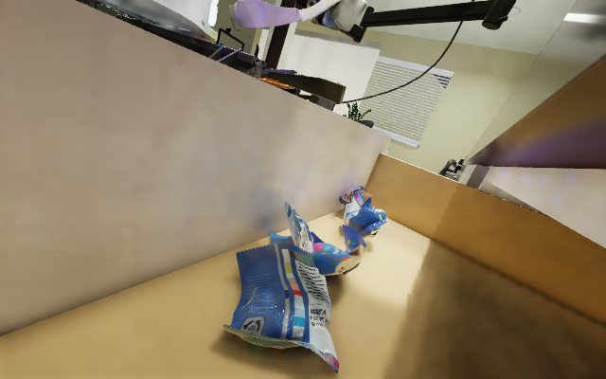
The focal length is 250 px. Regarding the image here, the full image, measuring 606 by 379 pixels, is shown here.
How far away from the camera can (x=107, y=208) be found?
0.354ft

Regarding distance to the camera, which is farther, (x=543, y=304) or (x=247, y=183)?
(x=543, y=304)

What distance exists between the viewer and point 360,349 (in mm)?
147

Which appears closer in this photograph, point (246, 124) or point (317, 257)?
point (246, 124)

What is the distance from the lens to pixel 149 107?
0.341 ft

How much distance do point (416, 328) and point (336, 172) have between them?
0.566 feet

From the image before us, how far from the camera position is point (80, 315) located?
11.3cm

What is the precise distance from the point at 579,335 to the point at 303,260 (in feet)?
0.998

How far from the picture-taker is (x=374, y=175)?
0.420m

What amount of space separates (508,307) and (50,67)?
372mm

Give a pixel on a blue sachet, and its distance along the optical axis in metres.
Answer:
(284,270), 0.163 metres

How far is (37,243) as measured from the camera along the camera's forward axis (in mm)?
93

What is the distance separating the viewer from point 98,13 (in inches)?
3.16

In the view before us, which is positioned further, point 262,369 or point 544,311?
point 544,311

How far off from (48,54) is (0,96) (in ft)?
0.057

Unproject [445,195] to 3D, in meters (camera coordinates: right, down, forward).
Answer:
(0.206, 0.009, 0.368)

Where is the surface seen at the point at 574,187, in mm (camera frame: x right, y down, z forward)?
(98, -1, 92)

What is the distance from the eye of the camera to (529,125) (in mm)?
62
